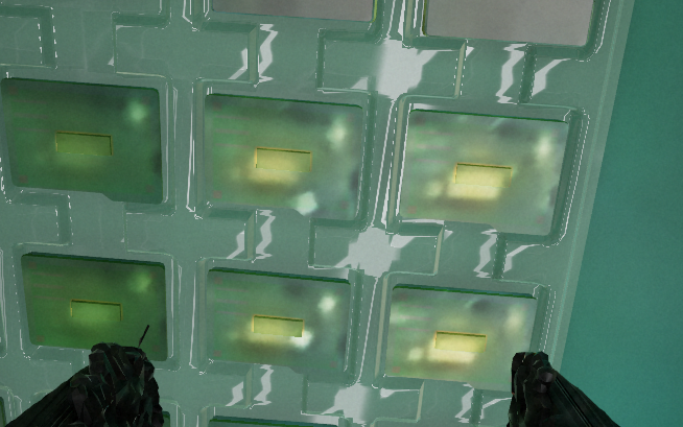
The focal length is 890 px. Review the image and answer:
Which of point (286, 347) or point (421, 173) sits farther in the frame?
point (286, 347)

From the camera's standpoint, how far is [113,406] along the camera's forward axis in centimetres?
8.6

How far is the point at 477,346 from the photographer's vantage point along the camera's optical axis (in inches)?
7.58

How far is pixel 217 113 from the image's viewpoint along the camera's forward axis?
0.173 metres

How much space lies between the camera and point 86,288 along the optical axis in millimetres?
193

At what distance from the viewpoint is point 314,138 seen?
0.174 metres

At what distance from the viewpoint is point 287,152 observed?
17.5 centimetres

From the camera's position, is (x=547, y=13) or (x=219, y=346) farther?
(x=219, y=346)

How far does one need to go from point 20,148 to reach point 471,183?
0.090 m

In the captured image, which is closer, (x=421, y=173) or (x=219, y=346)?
(x=421, y=173)

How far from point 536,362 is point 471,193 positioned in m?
0.090

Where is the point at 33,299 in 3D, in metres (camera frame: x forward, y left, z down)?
(0.195, 0.067, 0.019)

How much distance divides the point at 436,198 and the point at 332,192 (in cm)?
2.1

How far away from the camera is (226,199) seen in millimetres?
182

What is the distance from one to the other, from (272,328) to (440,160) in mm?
53

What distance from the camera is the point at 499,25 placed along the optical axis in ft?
0.529

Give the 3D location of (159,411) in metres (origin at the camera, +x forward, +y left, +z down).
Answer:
(0.101, 0.021, 0.022)

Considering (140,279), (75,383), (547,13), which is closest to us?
(75,383)

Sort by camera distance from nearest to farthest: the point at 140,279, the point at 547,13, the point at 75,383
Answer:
the point at 75,383 → the point at 547,13 → the point at 140,279

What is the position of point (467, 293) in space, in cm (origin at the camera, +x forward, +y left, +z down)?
(18.8, -2.7, 1.7)

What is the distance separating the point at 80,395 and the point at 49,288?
4.82 inches

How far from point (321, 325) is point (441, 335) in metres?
0.026

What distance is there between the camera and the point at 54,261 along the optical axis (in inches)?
7.51
